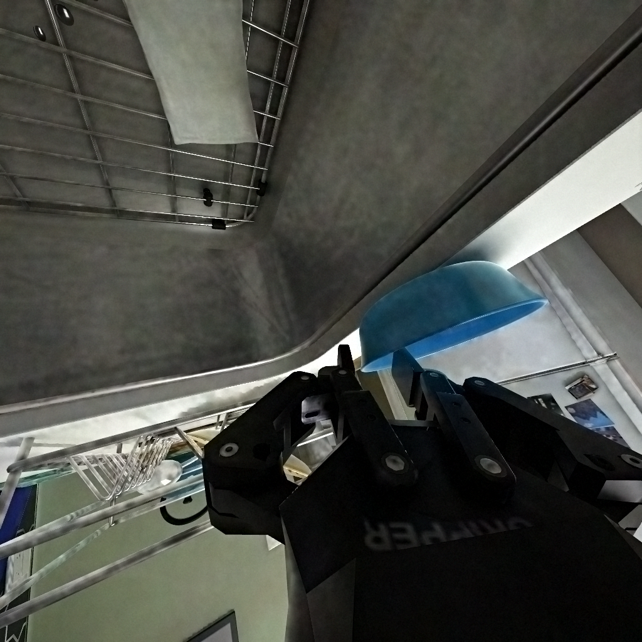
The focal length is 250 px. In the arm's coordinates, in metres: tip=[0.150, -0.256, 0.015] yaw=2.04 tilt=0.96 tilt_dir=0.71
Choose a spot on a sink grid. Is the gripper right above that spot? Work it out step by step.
Sink grid: pixel (261, 192)
Spot straight below the gripper: (364, 344)
Error right in the image ~ -0.036 m
Error up in the image ~ -0.073 m (measured in the arm's xy plane; from this camera angle, the point appears above the landing spot)
Image right, in the arm's axes = (cos(yaw), sin(yaw)) = (cos(2.04), sin(2.04)) = (-0.452, 0.892)
Image up, in the arm's axes = (-sin(yaw), cos(yaw)) = (-0.892, -0.452)
Move = error right * image right + error up * image up = -0.036 * (-0.452, 0.892) + (-0.073) * (-0.892, -0.452) = (0.081, 0.001) m
Target = tip + move = (0.150, -0.256) + (0.081, 0.001) = (0.231, -0.255) m
Distance to move = sqrt(0.081**2 + 0.001**2) = 0.081 m
Lined up (within 0.02 m)? 0.081 >= 0.02, so no
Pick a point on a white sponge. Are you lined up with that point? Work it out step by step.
White sponge: pixel (215, 75)
Spot straight below the gripper: (364, 344)
Error right in the image ~ -0.049 m
Error up in the image ~ 0.052 m
Image right, in the arm's axes = (cos(yaw), sin(yaw)) = (cos(2.04), sin(2.04)) = (-0.452, 0.892)
Image up, in the arm's axes = (-sin(yaw), cos(yaw)) = (-0.892, -0.452)
Move = error right * image right + error up * image up = -0.049 * (-0.452, 0.892) + 0.052 * (-0.892, -0.452) = (-0.024, -0.067) m
Target = tip + move = (0.150, -0.256) + (-0.024, -0.067) = (0.126, -0.323) m
Distance to move = sqrt((-0.024)**2 + (-0.067)**2) = 0.071 m
Lined up (within 0.02 m)? 0.071 >= 0.02, so no
